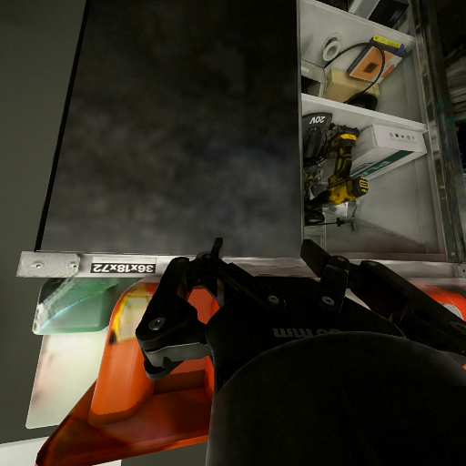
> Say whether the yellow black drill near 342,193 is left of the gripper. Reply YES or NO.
NO
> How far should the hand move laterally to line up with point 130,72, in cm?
left: 20.7 cm
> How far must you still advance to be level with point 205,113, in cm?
17.1 cm
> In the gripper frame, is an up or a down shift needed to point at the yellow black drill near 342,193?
up
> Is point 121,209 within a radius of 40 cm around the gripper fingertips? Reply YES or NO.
YES
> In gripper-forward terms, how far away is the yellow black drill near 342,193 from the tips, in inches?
10.8 in
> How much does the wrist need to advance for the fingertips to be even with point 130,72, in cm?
17.5 cm
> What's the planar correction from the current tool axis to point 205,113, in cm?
left: 8.3 cm; up: 17.8 cm
